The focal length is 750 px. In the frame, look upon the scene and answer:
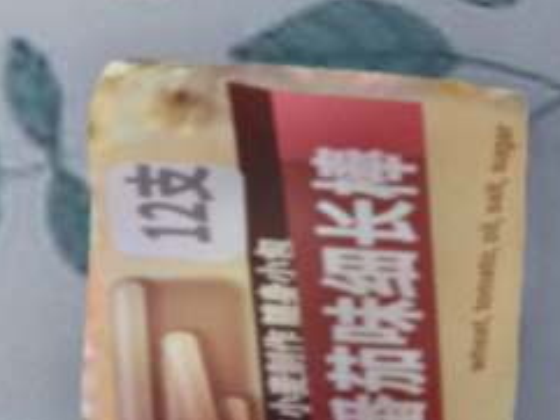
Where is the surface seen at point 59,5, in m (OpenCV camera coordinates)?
(-0.051, -0.047, 0.173)

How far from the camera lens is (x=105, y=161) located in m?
0.119

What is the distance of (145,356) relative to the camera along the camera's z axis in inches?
4.71

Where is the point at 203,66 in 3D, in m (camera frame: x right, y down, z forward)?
(-0.012, -0.023, 0.119)

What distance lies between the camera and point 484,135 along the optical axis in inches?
4.63

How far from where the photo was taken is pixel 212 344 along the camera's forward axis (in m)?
0.120

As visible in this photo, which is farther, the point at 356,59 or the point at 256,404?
the point at 356,59

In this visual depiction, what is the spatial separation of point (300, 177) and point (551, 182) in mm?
82

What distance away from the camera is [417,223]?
0.389ft

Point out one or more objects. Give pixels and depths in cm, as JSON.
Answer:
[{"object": "yellow snack box", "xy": [384, 358], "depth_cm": 12.0}]

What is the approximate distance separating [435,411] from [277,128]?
0.172 feet

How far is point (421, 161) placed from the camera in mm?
118

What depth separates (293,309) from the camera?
0.119 metres

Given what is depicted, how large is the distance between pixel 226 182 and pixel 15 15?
0.283 feet

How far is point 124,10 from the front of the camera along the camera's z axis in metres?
0.173
